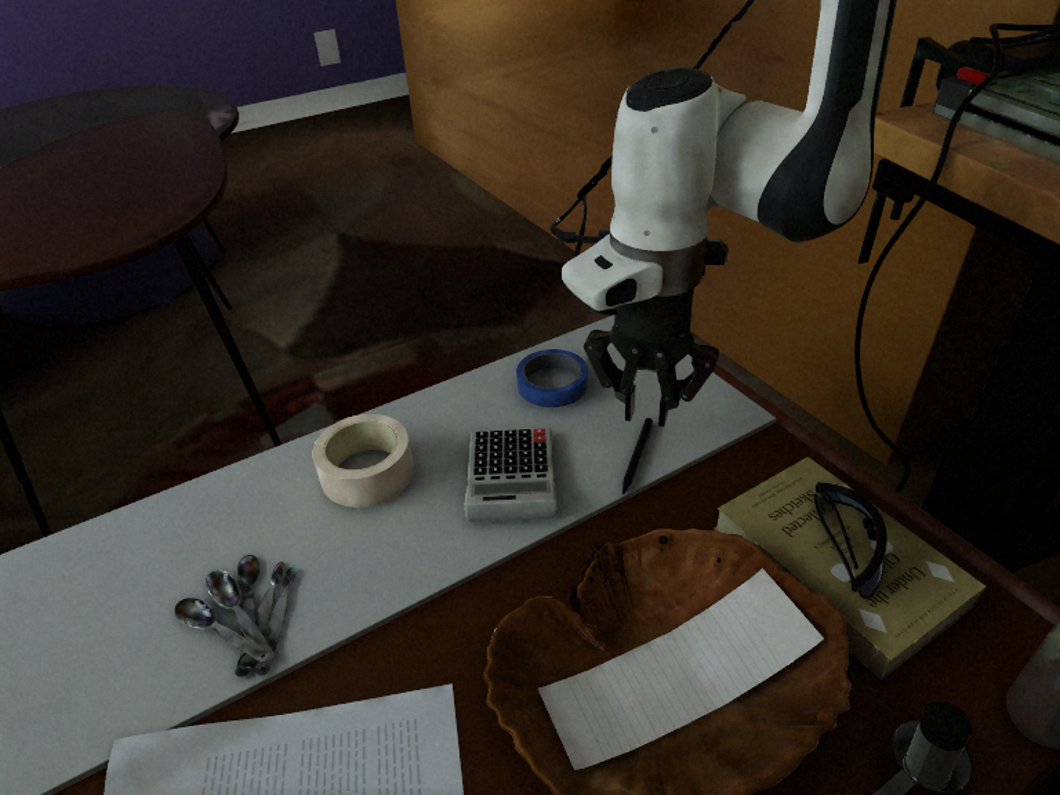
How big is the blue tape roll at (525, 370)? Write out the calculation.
Actual size ≈ 9.0 cm
Edges: (516, 378), (587, 378)
Size in pixels = 587 − 516 = 71 px
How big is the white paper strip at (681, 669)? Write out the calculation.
Actual size ≈ 23.5 cm
Edges: (559, 735), (797, 607)
Size in pixels = √((797 − 559)² + (735 − 607)²) = 270 px
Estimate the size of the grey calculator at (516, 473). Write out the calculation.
Actual size ≈ 9.6 cm
Edges: (468, 476), (554, 472)
Size in pixels = √((554 − 468)² + (476 − 472)²) = 86 px
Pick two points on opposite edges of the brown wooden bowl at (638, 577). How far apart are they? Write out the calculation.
Actual size ≈ 29.7 cm
Edges: (488, 661), (848, 661)
Size in pixels = 848 − 488 = 360 px
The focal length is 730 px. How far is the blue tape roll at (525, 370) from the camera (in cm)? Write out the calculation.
Depth = focal length × actual size / size in pixels = 730 × 9.0 / 71 = 92.5 cm
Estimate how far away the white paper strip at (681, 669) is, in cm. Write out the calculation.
Depth = focal length × actual size / size in pixels = 730 × 23.5 / 270 = 63.5 cm
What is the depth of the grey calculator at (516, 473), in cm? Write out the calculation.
Depth = focal length × actual size / size in pixels = 730 × 9.6 / 86 = 81.5 cm
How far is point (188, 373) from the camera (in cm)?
179.4
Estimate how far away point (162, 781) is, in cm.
59.2
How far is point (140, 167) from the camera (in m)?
1.407
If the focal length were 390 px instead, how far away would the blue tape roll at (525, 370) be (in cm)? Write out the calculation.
Depth = focal length × actual size / size in pixels = 390 × 9.0 / 71 = 49.4 cm
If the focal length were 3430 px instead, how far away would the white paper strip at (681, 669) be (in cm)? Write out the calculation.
Depth = focal length × actual size / size in pixels = 3430 × 23.5 / 270 = 298.5 cm
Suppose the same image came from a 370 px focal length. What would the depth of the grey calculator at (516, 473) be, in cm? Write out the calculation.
Depth = focal length × actual size / size in pixels = 370 × 9.6 / 86 = 41.3 cm
